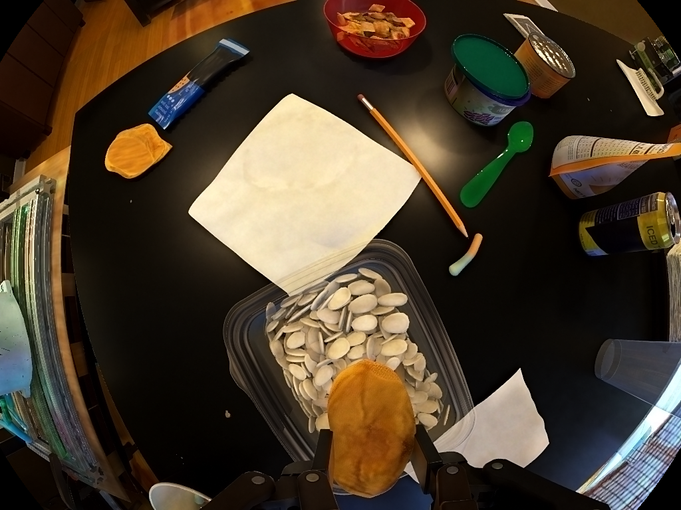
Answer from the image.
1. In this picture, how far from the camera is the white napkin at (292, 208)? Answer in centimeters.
24
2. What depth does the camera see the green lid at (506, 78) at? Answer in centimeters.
19
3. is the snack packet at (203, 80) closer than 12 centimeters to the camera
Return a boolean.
False
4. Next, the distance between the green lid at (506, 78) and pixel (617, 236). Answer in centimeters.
21
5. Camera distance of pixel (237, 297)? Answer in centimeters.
24
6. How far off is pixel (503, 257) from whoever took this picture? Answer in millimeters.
247
